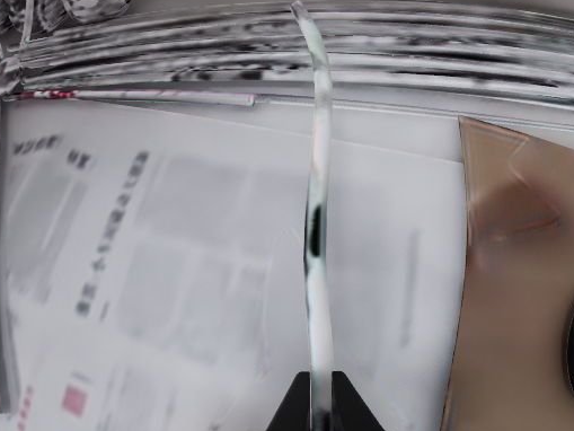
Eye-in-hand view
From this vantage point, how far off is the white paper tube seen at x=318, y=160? It's 122 millimetres away.
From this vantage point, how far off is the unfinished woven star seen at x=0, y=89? It's 262 millimetres away.
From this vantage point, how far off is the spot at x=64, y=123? It's 254 millimetres away.
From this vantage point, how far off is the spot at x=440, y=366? It's 160 millimetres away.
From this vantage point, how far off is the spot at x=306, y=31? It's 143 millimetres away.
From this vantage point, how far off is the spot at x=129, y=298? It's 194 millimetres away.
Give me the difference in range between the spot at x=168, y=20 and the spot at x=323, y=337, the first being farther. 159 millimetres more distance.
